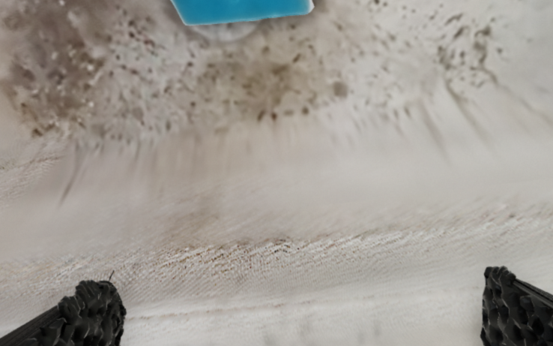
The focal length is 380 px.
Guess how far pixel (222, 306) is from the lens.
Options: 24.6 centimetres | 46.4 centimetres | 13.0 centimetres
13.0 centimetres

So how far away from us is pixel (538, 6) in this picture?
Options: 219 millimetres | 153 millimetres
219 millimetres

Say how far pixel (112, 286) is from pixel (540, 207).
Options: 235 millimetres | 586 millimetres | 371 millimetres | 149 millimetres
149 millimetres

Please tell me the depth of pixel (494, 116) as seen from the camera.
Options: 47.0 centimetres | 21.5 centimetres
21.5 centimetres

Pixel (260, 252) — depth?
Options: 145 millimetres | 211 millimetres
145 millimetres

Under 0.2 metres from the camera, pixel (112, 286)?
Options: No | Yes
Yes

